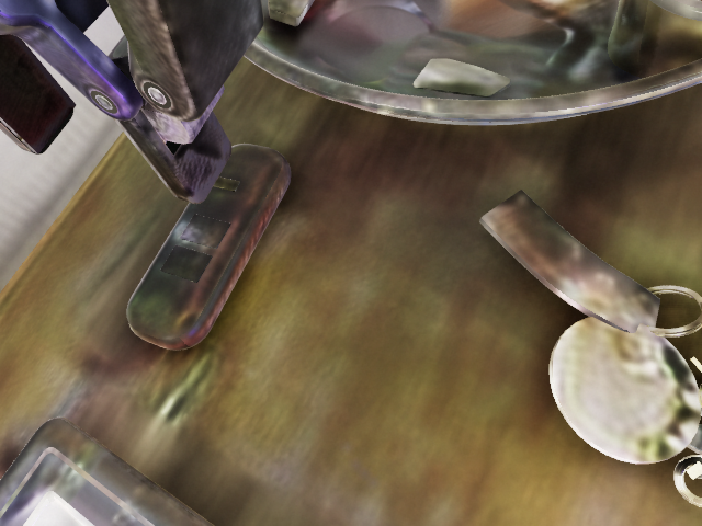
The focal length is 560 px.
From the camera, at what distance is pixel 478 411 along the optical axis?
0.18m

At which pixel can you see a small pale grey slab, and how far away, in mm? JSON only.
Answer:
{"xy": [475, 81], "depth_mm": 219}

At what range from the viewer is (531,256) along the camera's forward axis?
0.17 m

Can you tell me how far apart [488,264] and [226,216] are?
10.3 cm

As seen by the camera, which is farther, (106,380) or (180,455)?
(106,380)

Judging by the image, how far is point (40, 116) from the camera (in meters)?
0.17

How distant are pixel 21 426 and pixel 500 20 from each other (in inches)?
10.06

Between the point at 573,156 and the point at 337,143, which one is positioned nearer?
the point at 573,156

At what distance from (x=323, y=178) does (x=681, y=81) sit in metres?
0.13

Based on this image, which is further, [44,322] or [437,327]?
[44,322]

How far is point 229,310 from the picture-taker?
0.710 feet

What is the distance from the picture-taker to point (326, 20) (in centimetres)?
26.4

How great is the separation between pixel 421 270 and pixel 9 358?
173 mm

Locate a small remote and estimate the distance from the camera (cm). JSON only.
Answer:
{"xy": [248, 185], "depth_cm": 22.7}

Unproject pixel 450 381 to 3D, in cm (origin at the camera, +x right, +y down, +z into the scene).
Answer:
(3.2, 3.9, 18.2)

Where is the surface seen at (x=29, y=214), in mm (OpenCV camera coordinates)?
(-146, -22, 254)

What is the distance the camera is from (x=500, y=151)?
221mm

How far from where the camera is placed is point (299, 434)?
186 millimetres

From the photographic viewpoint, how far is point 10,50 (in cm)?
15.5
